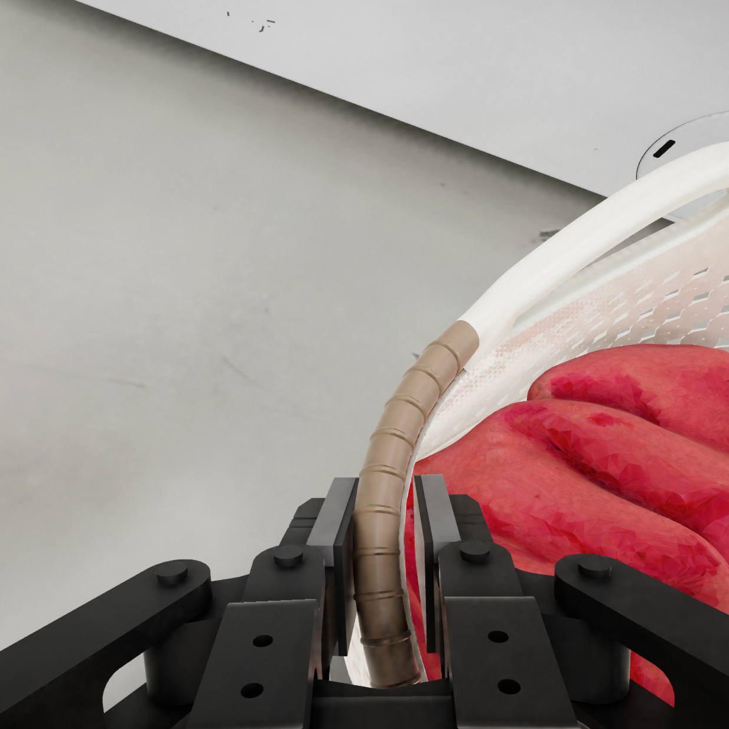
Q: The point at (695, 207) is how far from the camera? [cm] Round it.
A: The depth at the point at (695, 207) is 46cm.
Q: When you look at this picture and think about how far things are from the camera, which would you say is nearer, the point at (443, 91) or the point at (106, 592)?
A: Weighing the point at (443, 91) against the point at (106, 592) for camera distance, the nearer is the point at (106, 592).
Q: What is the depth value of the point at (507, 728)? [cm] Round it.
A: The z-distance from the camera to the point at (507, 728) is 6cm.
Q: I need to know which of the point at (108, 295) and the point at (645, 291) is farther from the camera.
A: From the camera's viewpoint, the farther of the point at (108, 295) and the point at (645, 291) is the point at (108, 295).
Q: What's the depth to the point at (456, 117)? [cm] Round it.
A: The distance from the camera to the point at (456, 117) is 44cm.
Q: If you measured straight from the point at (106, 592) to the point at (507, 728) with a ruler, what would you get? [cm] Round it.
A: From the point at (106, 592) to the point at (507, 728) it is 7cm.
